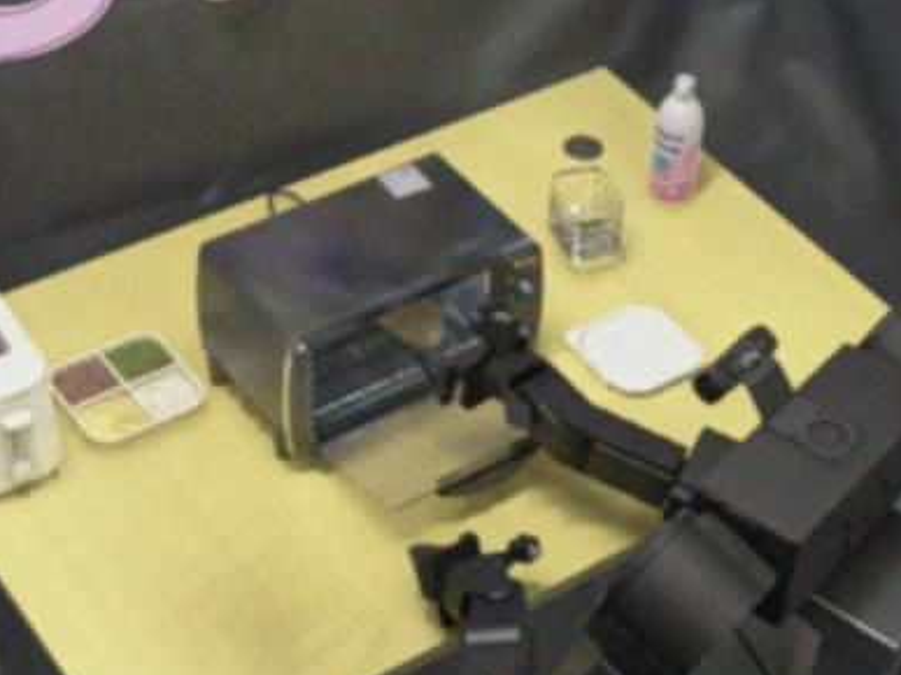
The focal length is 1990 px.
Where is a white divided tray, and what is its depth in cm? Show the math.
Position in the image: (103, 443)
Endpoints: (69, 414), (183, 365)
Size in pixels = √((183 − 69)² + (414 − 365)²) = 124 px
Real size ≈ 15.8 cm
Depth = focal length × real size ÷ size in pixels = 1990 × 15.8 ÷ 124 = 253.6 cm
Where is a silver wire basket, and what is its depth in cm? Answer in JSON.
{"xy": [585, 250], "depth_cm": 271.5}
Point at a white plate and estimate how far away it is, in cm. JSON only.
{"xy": [634, 331], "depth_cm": 266.1}
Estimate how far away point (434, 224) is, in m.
2.466
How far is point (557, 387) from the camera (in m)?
2.321
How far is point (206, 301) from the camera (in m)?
2.432
